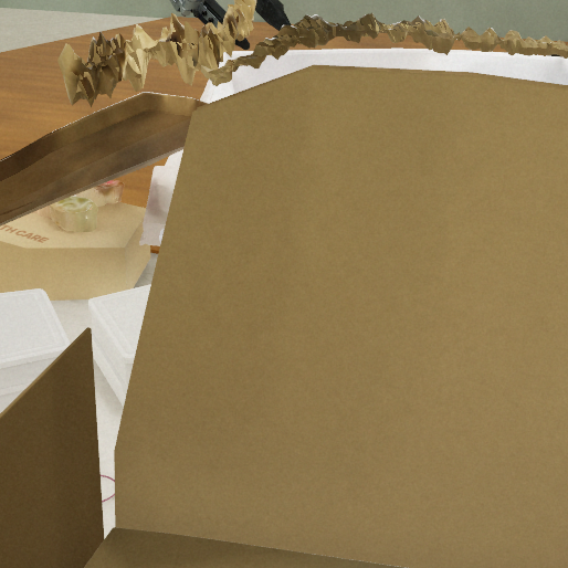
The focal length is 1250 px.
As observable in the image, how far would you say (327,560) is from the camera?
485 millimetres

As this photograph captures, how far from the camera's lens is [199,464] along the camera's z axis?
51.6 centimetres

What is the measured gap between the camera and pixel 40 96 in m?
2.135

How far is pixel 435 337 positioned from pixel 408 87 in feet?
0.324

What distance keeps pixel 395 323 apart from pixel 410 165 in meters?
0.063

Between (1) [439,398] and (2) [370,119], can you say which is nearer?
(2) [370,119]

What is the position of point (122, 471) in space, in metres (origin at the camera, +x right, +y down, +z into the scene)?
(-0.068, 0.078, 0.521)

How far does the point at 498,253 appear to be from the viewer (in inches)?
18.64

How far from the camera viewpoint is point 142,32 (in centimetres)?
47.0

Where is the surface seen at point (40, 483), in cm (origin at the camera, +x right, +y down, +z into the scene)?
(-9.1, 7.5, 46.7)

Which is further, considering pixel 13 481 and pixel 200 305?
pixel 200 305

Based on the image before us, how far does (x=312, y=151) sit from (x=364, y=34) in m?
0.048

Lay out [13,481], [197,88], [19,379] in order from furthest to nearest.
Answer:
[197,88] → [19,379] → [13,481]

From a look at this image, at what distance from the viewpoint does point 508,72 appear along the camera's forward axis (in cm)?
80.9

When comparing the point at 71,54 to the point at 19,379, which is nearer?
the point at 71,54

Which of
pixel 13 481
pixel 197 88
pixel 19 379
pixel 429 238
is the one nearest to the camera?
pixel 13 481

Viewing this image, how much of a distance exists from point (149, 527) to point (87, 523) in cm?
2.9

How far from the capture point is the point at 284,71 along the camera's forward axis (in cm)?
81.3

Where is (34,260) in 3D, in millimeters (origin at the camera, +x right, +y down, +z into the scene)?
(-269, -26, 1350)

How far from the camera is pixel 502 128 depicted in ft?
1.509

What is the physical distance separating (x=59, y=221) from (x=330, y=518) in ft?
3.069

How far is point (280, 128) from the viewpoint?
0.456 meters

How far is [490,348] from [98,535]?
182 millimetres
